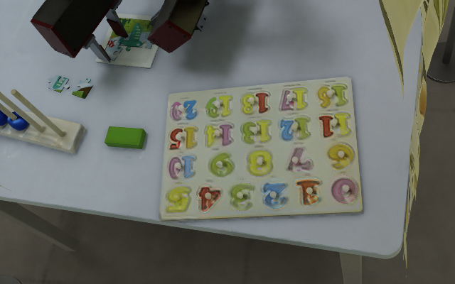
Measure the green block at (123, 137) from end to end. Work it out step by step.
True size ≈ 6.3 cm
Edge pixels: (105, 136), (144, 139)
Apparent size = √((144 − 105)² + (139 − 136)²) = 39 px
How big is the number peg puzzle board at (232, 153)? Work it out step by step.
True size ≈ 28.7 cm
Edge pixels: (163, 159), (356, 144)
Apparent size = √((356 − 163)² + (159 − 144)²) = 194 px
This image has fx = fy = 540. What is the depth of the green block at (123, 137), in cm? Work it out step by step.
Distance = focal length × true size / apparent size = 540 × 6.3 / 39 = 87.2 cm
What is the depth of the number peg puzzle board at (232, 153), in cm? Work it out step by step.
Distance = focal length × true size / apparent size = 540 × 28.7 / 194 = 79.9 cm
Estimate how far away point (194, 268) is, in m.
1.521
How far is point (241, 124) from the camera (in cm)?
82.7
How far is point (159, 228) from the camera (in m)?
1.595
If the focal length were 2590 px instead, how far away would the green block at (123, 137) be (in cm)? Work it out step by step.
Distance = focal length × true size / apparent size = 2590 × 6.3 / 39 = 418.4 cm
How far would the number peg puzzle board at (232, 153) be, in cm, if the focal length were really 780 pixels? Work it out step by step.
Distance = focal length × true size / apparent size = 780 × 28.7 / 194 = 115.4 cm
